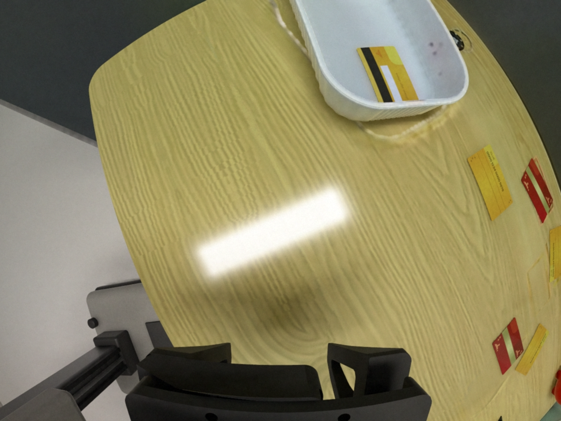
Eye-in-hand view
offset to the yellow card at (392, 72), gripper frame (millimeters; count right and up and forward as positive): 133, 265, 87
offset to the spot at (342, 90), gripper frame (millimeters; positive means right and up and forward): 51, 196, 25
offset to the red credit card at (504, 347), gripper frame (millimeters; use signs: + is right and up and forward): 329, -100, 91
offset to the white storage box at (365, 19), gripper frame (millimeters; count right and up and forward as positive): 112, 352, 88
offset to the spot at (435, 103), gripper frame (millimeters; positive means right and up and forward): 143, 196, 26
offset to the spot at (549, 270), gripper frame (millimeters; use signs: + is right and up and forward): 432, 6, 92
